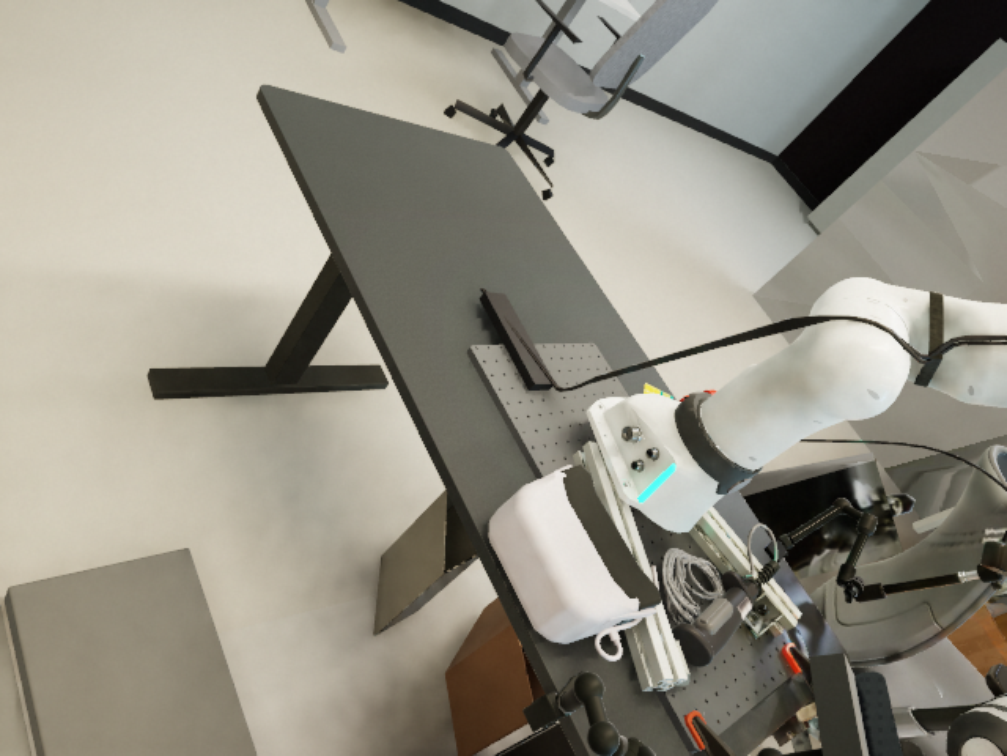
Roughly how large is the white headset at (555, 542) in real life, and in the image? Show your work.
Actual size ≈ 19.5 cm
Endpoints: (519, 490), (618, 631)
Size in the image = √((618 − 519)² + (631 − 490)²) = 172 px
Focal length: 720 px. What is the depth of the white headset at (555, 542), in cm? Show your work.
Depth = focal length × actual size / size in the image = 720 × 19.5 / 172 = 81.6 cm
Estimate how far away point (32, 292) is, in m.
1.570
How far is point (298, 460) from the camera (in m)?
1.691
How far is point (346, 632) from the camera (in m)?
1.494
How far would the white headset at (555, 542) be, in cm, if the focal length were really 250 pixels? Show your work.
Depth = focal length × actual size / size in the image = 250 × 19.5 / 172 = 28.3 cm
